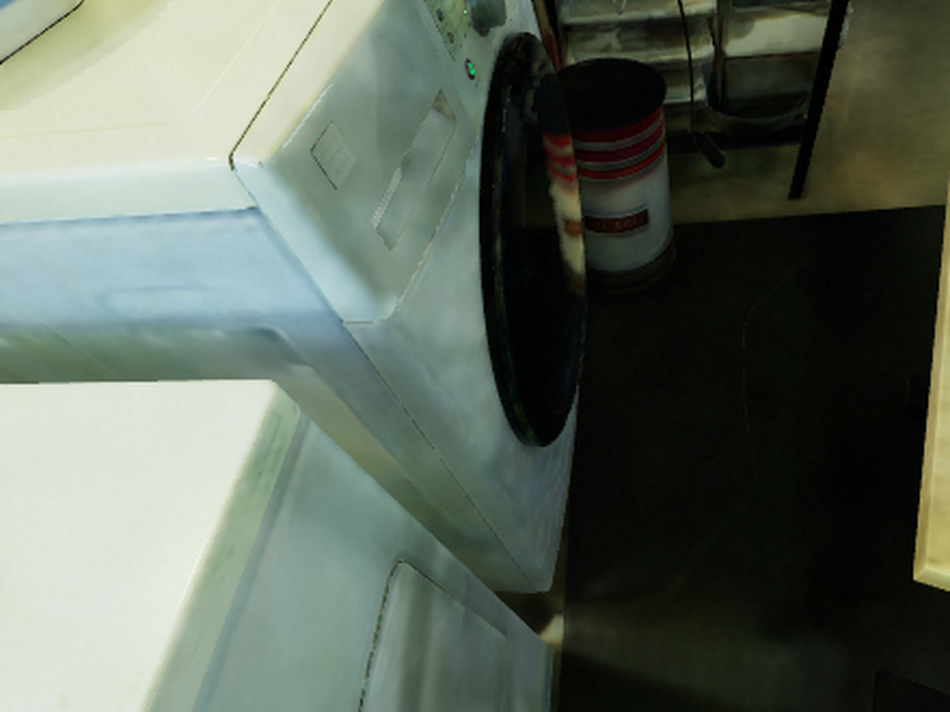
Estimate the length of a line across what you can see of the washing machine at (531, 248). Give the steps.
True size ≈ 49.1 cm
Edges: (521, 32), (542, 446)
Apparent size = √((542 − 521)² + (446 − 32)²) = 415 px
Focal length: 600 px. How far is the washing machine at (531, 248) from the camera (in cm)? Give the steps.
Depth = focal length × true size ÷ apparent size = 600 × 49.1 ÷ 415 = 71.0 cm
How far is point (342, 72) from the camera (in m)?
0.388
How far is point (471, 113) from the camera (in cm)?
55.8
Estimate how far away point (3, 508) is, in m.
0.324
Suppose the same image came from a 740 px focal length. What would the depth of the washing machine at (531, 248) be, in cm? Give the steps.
Depth = focal length × true size ÷ apparent size = 740 × 49.1 ÷ 415 = 87.6 cm
